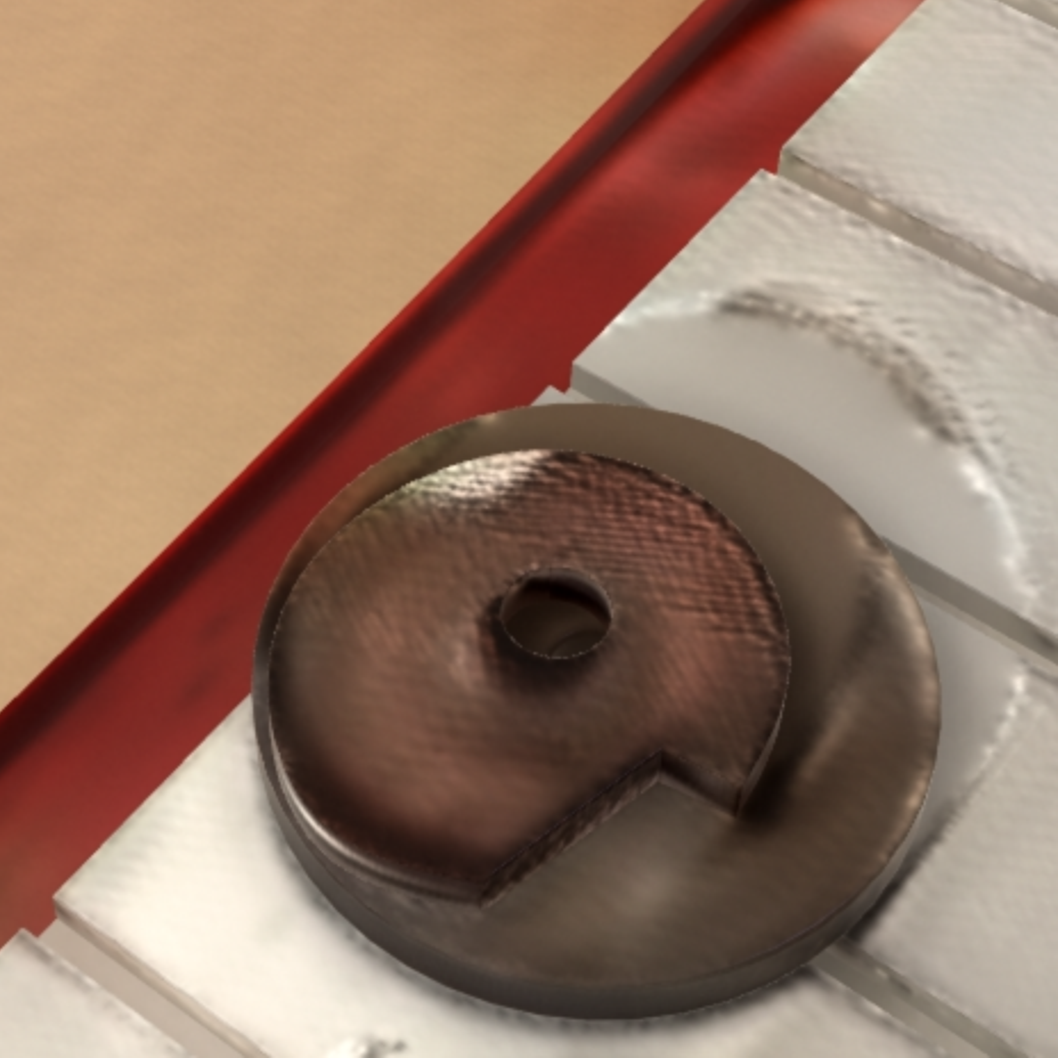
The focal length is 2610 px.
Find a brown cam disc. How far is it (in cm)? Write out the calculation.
Pixel: (448, 723)
Opposite edges: (274, 761), (768, 576)
Size in the image = √((768 - 274)² + (761 - 576)²) = 528 px
Physical size ≈ 10.9 cm
Depth = focal length · physical size / size in the image = 2610 · 10.9 / 528 = 53.9 cm
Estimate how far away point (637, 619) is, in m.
0.528
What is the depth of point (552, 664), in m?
0.521
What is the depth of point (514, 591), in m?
0.537
